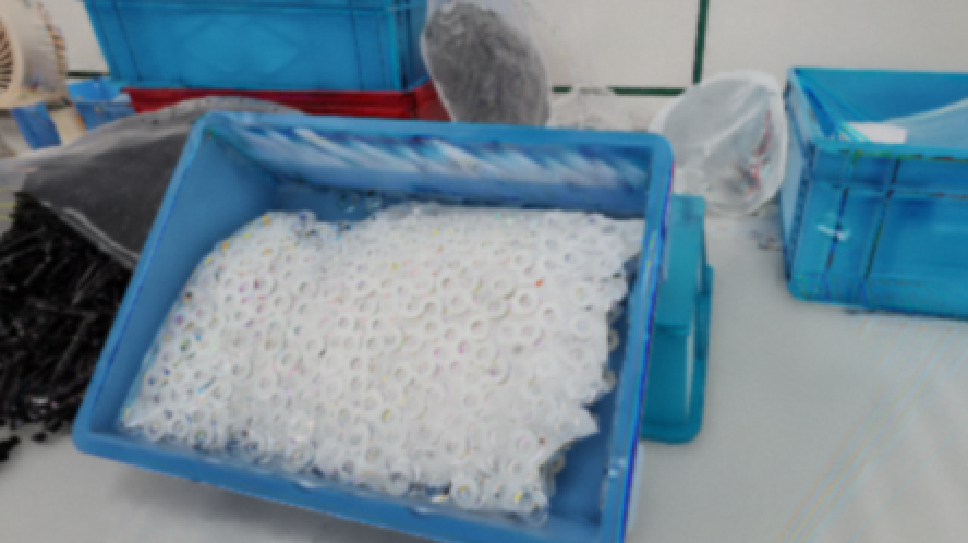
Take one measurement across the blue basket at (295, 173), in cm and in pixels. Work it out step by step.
True size ≈ 17.0 cm
Edges: (343, 516), (437, 122)
Size in pixels = √((437 - 343)² + (516 - 122)²) = 405 px
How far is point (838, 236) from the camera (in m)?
0.400
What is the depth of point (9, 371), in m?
0.340
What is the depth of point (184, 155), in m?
0.295
